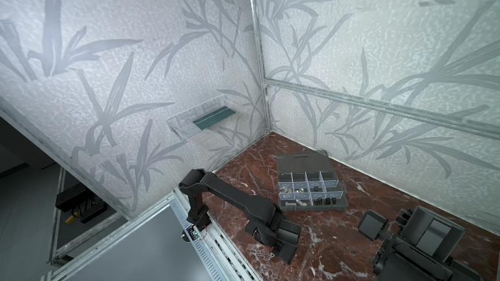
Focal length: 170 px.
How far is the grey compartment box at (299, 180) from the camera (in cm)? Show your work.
Physical span ≈ 30.3 cm
Endpoints: (277, 181), (339, 179)
Span in pixels = √((339 - 277)² + (181 - 179)²) = 62 px
Distance from the camera = focal length · physical span / span in pixels = 170 · 30.3 / 62 = 83.1 cm
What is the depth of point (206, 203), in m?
0.934
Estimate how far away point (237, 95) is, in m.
1.088
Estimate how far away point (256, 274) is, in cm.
66.3
